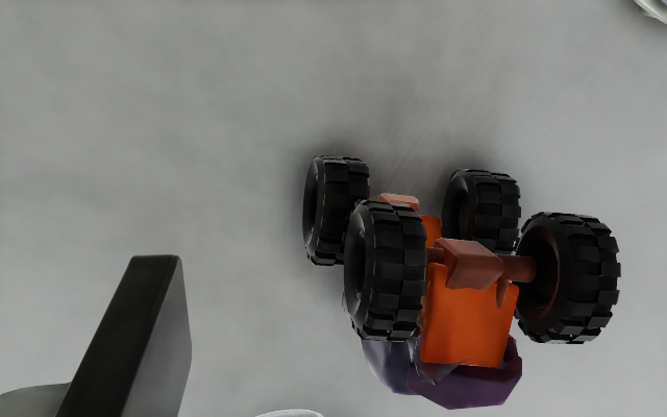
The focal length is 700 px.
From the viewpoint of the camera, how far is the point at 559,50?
0.618ft

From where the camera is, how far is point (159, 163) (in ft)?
0.58

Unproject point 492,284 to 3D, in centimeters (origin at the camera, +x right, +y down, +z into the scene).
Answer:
(3.2, 1.5, 14.4)

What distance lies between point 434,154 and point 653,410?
13.8 centimetres

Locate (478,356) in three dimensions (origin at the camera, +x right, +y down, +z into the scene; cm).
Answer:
(3.0, 3.1, 14.7)

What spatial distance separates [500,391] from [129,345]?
9.0 centimetres

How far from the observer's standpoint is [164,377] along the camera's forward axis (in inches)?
3.84

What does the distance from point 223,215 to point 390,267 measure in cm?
7.3

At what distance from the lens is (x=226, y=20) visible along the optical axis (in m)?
0.17

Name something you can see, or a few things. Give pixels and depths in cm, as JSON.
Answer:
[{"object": "toy truck", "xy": [435, 314], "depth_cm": 14.1}]

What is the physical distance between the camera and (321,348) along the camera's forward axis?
0.692 ft

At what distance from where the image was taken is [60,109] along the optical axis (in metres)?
0.17

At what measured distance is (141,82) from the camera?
0.552ft

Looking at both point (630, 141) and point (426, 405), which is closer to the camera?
point (630, 141)

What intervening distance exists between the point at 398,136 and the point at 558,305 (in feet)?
0.22

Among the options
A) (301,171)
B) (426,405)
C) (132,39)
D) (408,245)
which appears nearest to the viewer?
(408,245)

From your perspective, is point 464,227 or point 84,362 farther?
point 464,227

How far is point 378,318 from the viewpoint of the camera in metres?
0.13
